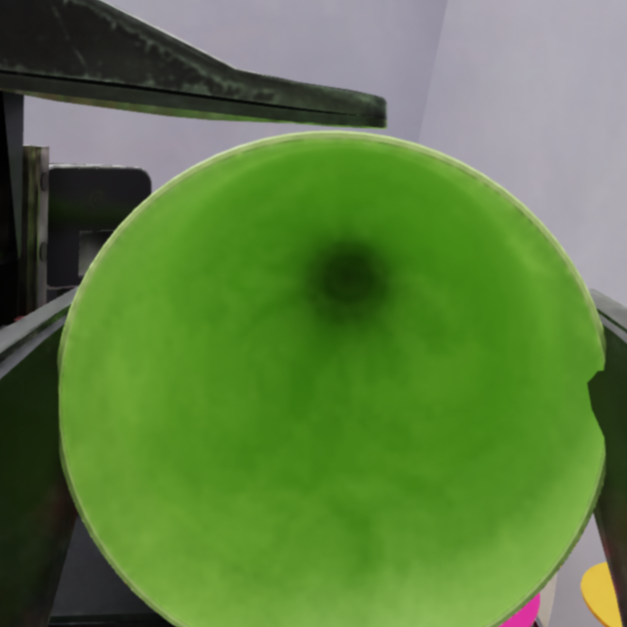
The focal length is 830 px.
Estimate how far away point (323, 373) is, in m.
0.213
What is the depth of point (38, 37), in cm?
14.5
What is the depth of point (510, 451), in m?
0.158
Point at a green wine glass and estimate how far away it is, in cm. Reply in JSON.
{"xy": [358, 323], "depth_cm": 22.4}
